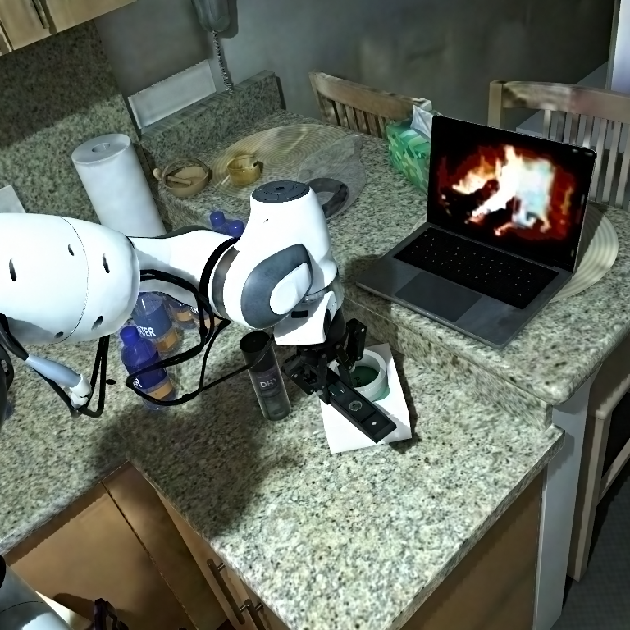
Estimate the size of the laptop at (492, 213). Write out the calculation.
Real size ~ 34.3 cm
Edge pixels: (442, 324), (529, 134)
Size in the image = sqrt((529 - 442)**2 + (324 - 134)**2) = 209 px
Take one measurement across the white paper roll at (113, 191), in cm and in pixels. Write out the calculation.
Real size ~ 13.5 cm
Edge pixels: (90, 200), (146, 179)
Size in the image = sqrt((146 - 90)**2 + (200 - 179)**2) = 60 px
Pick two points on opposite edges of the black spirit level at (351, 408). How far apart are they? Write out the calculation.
Real size ~ 4.2 cm
Edge pixels: (344, 417), (363, 395)
Size in the image = sqrt((363 - 344)**2 + (417 - 395)**2) = 29 px
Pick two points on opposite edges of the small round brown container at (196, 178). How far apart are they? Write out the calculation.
Real size ~ 11.2 cm
Edge pixels: (160, 176), (207, 176)
Size in the image = 207 - 160 = 47 px
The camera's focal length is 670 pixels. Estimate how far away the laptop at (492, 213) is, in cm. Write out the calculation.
Distance = focal length * real size / size in the image = 670 * 34.3 / 209 = 110.0 cm
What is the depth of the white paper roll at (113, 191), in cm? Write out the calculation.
Distance = focal length * real size / size in the image = 670 * 13.5 / 60 = 150.8 cm
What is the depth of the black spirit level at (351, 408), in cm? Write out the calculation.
Distance = focal length * real size / size in the image = 670 * 4.2 / 29 = 97.0 cm
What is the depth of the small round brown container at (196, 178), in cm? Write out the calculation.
Distance = focal length * real size / size in the image = 670 * 11.2 / 47 = 159.7 cm
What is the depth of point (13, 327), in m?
0.51
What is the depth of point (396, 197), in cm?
144.6
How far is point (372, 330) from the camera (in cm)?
128.8
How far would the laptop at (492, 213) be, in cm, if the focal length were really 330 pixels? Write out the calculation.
Distance = focal length * real size / size in the image = 330 * 34.3 / 209 = 54.2 cm
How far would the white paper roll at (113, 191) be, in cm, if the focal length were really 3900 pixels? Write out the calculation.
Distance = focal length * real size / size in the image = 3900 * 13.5 / 60 = 877.5 cm
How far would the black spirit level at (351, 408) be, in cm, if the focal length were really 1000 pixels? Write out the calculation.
Distance = focal length * real size / size in the image = 1000 * 4.2 / 29 = 144.8 cm
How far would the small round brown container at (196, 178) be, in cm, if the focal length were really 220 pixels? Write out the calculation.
Distance = focal length * real size / size in the image = 220 * 11.2 / 47 = 52.4 cm
